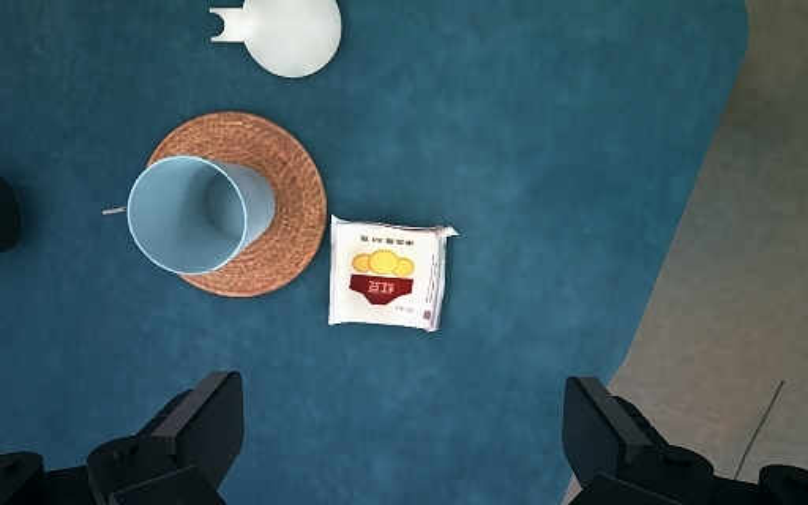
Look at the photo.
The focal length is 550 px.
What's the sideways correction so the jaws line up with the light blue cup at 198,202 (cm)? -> left 17.3 centimetres
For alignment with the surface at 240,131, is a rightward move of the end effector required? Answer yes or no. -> no
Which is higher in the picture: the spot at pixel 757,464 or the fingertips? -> the fingertips
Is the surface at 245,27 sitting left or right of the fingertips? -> left
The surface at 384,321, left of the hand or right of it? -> left
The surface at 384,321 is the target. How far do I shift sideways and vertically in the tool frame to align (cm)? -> left 2.1 centimetres, then down 6.8 centimetres
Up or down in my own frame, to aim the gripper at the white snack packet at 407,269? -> down
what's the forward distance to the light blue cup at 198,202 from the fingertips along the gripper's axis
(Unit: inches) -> 11.9 inches
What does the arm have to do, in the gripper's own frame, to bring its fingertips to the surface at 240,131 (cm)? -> left 13.9 centimetres, then up 8.6 centimetres, then forward 31.4 centimetres
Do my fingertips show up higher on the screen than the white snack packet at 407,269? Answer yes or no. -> no
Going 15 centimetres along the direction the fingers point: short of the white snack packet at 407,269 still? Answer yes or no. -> yes
